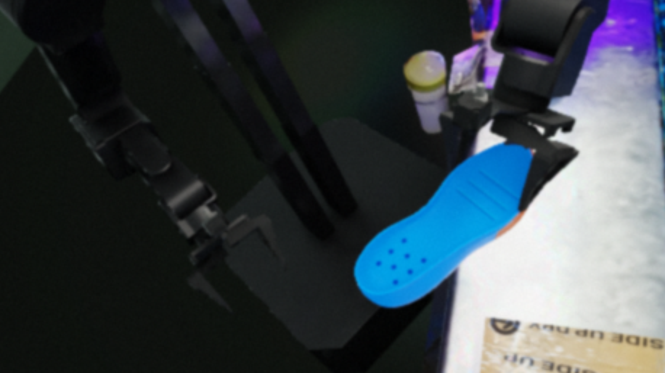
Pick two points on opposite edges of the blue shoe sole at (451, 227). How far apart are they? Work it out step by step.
Real span ≈ 7.3 cm
Opposite edges: (431, 200), (472, 253)
Span in pixels = √((472 - 431)² + (253 - 200)²) = 67 px
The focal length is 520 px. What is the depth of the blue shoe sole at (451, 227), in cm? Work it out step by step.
Depth = focal length × real span / span in pixels = 520 × 7.3 / 67 = 56.7 cm
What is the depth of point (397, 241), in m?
0.56
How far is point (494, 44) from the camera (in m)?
0.50
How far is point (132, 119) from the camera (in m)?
0.89
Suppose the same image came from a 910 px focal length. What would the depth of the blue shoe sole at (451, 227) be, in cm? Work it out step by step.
Depth = focal length × real span / span in pixels = 910 × 7.3 / 67 = 99.1 cm
